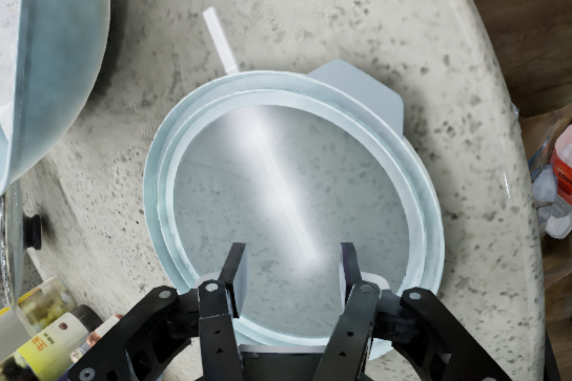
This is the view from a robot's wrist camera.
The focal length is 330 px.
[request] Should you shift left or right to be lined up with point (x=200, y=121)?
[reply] Point (x=200, y=121)? left.
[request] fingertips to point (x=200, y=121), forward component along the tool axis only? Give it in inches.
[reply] Around 1.2 inches forward.
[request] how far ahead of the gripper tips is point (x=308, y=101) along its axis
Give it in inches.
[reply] Around 0.4 inches forward.
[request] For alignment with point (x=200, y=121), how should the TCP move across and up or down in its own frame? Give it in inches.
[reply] The gripper should go 2.2 inches left and 2.7 inches up.
